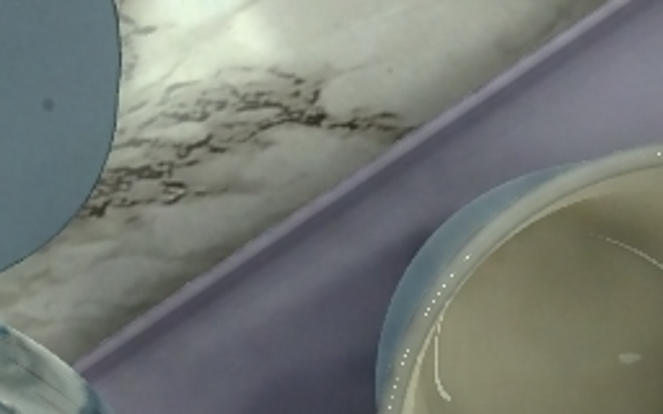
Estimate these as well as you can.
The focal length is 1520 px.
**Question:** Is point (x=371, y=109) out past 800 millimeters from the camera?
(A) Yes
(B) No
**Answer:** B

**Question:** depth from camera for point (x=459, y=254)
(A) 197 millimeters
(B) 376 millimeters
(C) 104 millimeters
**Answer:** A

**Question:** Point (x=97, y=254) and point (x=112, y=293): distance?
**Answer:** 8 millimeters

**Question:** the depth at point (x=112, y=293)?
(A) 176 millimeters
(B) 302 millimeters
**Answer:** B

